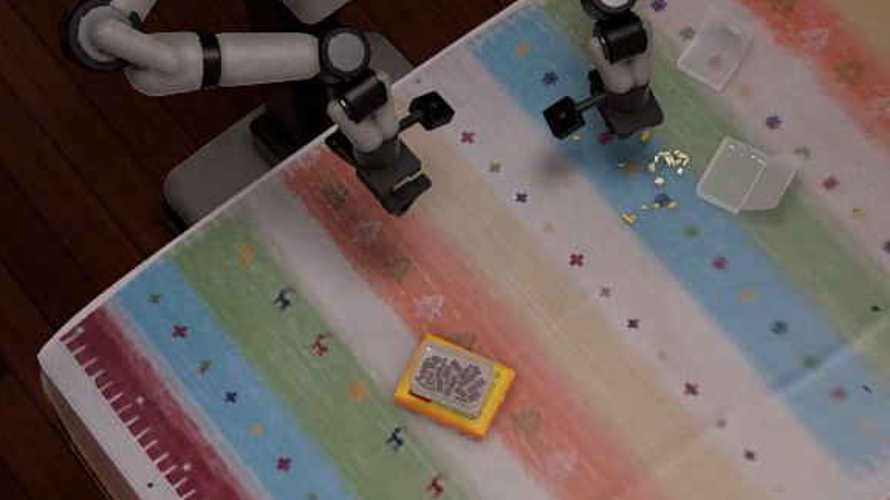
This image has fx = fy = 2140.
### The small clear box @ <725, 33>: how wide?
Approximately 0.07 m.

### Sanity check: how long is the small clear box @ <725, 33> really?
Approximately 0.10 m.

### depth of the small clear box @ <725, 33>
Approximately 2.95 m.

